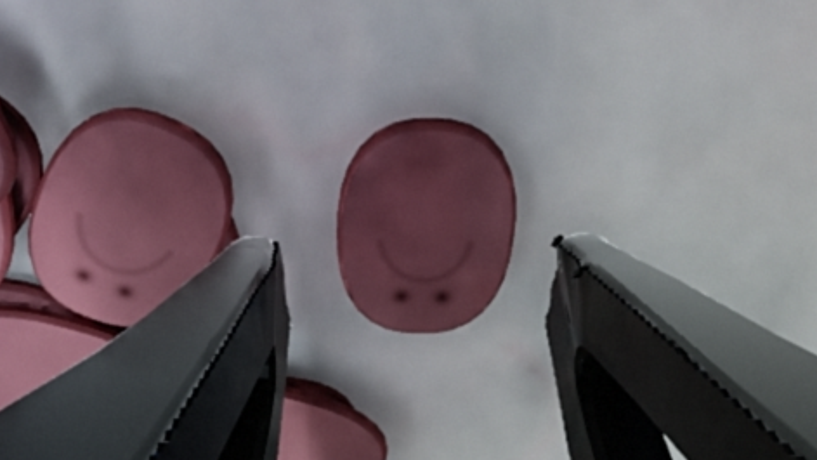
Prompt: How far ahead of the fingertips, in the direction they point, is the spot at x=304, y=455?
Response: Approximately 0.008 m

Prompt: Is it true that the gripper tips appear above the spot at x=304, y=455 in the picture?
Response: Yes

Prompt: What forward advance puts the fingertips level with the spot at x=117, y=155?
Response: Approximately 0.009 m

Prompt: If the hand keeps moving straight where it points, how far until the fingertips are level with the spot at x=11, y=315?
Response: Approximately 0.010 m

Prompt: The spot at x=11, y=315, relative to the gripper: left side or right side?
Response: Left

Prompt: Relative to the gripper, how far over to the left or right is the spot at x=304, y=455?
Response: Left by 0.017 m

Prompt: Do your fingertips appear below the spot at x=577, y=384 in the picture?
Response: No

